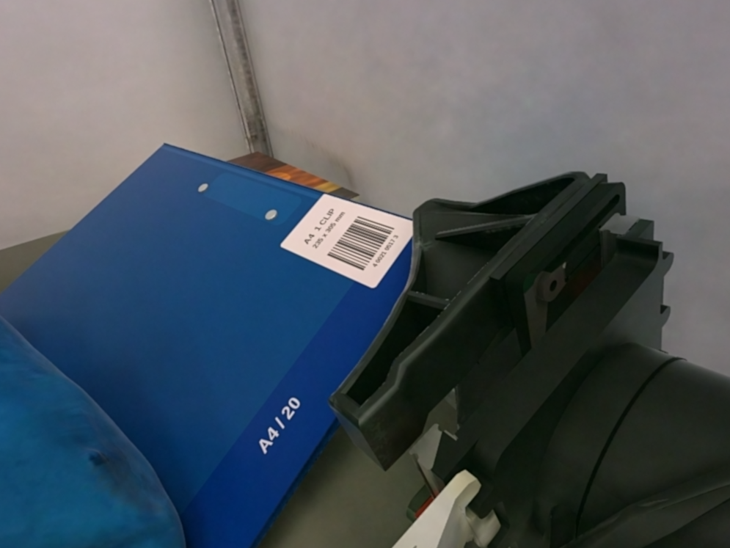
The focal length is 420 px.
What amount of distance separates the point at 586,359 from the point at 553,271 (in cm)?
2.3

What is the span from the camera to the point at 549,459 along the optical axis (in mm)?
97

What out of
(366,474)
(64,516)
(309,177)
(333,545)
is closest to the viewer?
(64,516)

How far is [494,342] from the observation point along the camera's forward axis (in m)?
0.117

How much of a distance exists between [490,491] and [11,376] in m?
0.151

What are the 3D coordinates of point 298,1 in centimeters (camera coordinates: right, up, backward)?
(-5.2, 21.5, -33.3)

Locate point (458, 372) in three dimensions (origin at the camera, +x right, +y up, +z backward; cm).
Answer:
(2.4, -2.5, -10.8)

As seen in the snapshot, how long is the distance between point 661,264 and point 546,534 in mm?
72

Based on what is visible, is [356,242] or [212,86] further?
[212,86]

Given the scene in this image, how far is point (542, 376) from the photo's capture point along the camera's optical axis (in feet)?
0.313

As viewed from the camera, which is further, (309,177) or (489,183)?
(309,177)

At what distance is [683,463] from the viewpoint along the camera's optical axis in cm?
8.1

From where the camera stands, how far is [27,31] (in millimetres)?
395

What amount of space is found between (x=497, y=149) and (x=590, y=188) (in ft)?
0.349

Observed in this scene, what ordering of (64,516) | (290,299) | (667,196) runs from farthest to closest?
(290,299), (667,196), (64,516)

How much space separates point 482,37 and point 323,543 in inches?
9.35

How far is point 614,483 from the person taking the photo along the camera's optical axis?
0.087m

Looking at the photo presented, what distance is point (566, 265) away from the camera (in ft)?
0.368

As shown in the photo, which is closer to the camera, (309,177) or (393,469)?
(393,469)

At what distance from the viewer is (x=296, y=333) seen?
207mm

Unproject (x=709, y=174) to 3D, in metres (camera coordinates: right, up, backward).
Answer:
(0.117, 0.034, -0.143)

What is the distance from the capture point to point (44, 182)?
0.452 m

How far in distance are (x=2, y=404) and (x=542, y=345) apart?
156 millimetres
